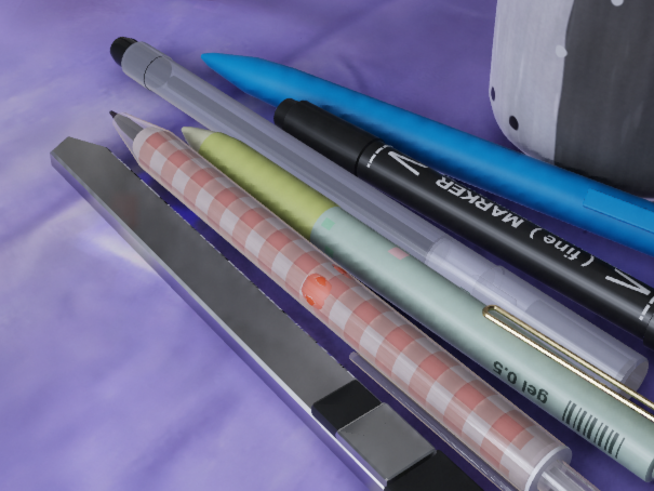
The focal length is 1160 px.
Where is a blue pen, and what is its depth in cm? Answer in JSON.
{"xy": [533, 182], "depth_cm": 23.8}
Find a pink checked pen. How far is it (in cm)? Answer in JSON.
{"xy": [388, 346], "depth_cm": 20.0}
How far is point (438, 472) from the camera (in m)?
0.182
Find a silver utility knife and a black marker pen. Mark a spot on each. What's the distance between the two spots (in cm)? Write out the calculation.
Silver utility knife: pixel (148, 217), depth ≈ 23.4 cm
Black marker pen: pixel (617, 288), depth ≈ 21.0 cm
Offset in the image plane ≈ 8.8 cm
Depth offset = 23.4 - 21.0 = 2.4 cm
Total distance = sqrt(offset in the image plane^2 + depth offset^2) = sqrt(8.8^2 + 2.4^2) = 9.1 cm
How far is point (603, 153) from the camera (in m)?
0.235
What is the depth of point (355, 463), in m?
0.186
